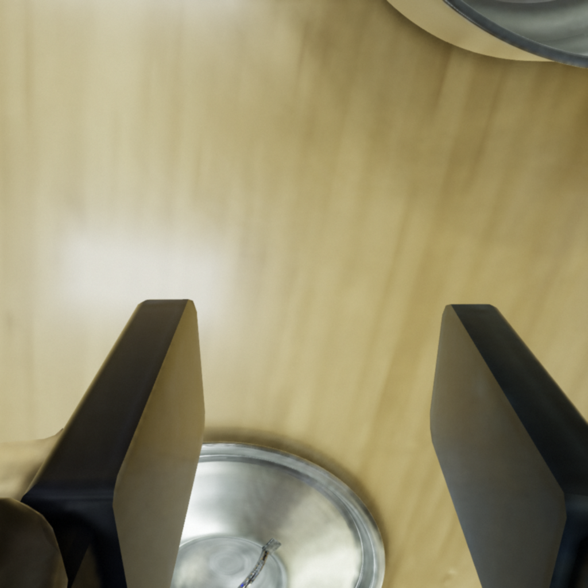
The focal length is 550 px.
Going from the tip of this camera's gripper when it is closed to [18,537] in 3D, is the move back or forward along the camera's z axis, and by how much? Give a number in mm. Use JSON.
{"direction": "back", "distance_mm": 45}

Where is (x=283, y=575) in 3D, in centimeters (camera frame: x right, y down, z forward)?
(-0.4, 10.5, 20.5)

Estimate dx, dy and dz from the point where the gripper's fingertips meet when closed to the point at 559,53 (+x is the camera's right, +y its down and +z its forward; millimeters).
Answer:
(40, -49, 13)

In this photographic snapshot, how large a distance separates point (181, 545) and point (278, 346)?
0.085 meters

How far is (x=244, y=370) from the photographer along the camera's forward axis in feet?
0.595

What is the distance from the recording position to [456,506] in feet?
0.220

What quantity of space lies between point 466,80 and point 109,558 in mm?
142

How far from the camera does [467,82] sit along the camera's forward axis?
14.6 cm

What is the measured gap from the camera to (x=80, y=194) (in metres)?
0.158

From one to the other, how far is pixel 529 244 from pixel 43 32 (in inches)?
5.75

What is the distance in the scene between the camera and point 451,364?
0.070m

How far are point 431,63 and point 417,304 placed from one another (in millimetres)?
70

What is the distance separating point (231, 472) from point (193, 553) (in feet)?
0.135

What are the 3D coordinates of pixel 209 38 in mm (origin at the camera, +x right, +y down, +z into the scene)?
(-22, -66, 142)

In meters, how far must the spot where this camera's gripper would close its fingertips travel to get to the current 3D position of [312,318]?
0.096

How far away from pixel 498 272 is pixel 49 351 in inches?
5.69

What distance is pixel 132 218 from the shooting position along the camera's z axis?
0.161 meters

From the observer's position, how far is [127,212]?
0.160 m

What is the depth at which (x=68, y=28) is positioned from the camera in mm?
141

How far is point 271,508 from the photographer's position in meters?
0.197

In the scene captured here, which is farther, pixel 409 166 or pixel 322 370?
pixel 322 370

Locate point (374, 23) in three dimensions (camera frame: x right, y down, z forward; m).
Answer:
(0.021, -0.069, 0.140)

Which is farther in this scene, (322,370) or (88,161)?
(322,370)

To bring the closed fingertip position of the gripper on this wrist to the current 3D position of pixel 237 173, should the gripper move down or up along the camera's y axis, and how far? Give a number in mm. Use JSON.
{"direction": "up", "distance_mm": 43}
